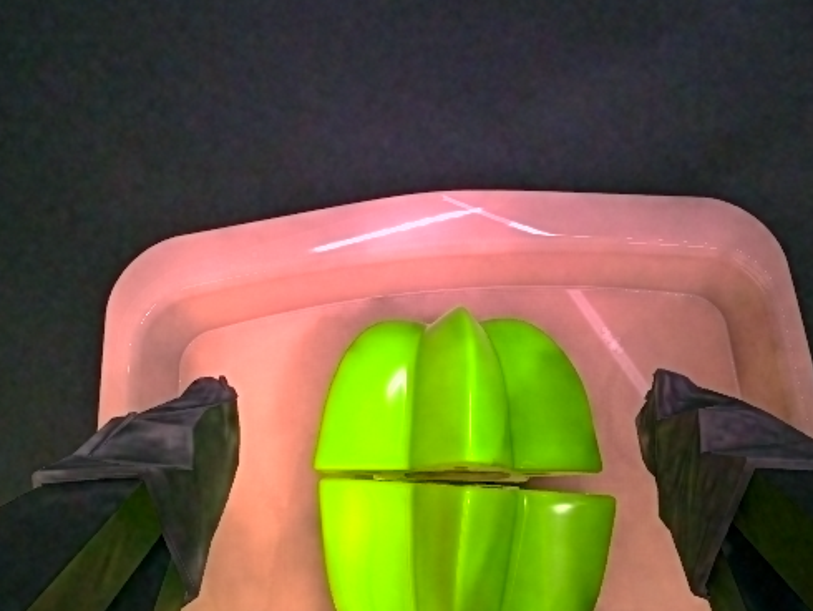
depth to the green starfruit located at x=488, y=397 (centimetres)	11.5
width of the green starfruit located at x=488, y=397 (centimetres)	3.0
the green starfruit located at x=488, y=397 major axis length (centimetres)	4.7
